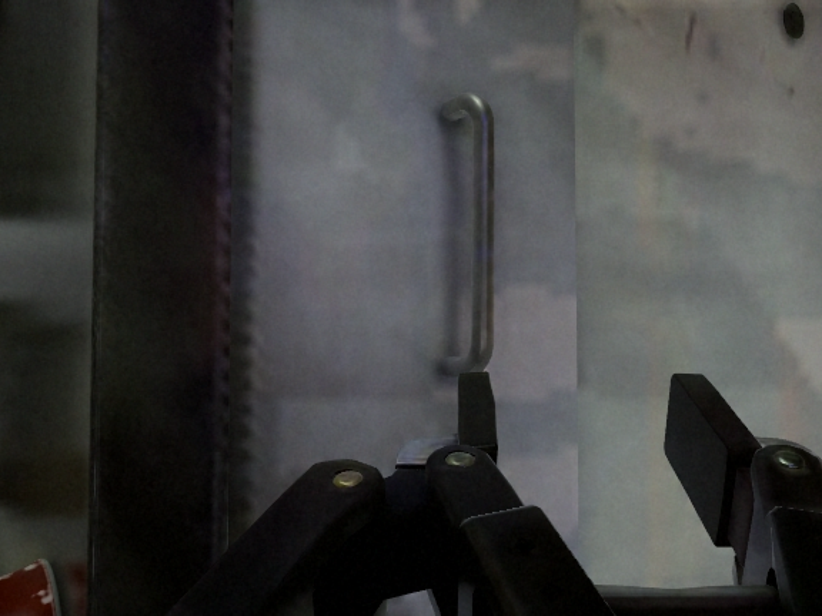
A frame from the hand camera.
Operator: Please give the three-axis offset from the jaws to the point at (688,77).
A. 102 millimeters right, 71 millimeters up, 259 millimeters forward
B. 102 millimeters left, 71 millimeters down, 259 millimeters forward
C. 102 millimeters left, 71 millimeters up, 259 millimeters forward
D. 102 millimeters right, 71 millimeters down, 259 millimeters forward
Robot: A
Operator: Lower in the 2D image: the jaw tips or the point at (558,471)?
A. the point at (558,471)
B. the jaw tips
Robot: A
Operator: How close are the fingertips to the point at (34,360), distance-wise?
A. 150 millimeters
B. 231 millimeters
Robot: B
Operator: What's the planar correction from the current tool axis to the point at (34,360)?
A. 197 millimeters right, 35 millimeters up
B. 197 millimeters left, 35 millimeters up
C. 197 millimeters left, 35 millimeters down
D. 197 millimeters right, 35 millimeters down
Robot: C
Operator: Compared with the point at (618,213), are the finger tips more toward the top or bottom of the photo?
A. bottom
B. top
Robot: A
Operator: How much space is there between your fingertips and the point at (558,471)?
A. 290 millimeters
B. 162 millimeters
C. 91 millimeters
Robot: B
